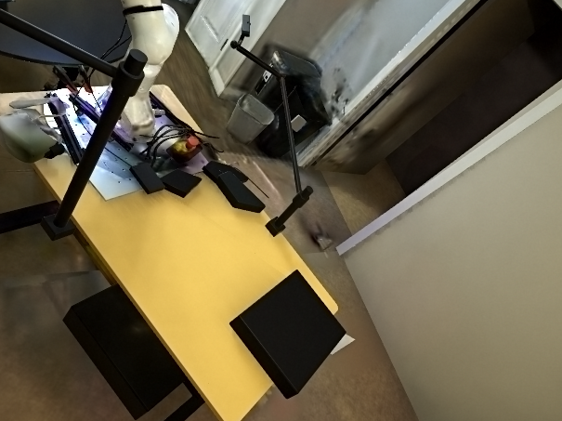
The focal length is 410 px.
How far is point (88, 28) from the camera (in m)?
1.70
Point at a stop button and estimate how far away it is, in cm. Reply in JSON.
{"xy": [181, 155], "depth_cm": 154.1}
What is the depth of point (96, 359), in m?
1.56
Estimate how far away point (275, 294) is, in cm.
141.7
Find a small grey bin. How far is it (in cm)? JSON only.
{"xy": [243, 122], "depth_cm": 303.6}
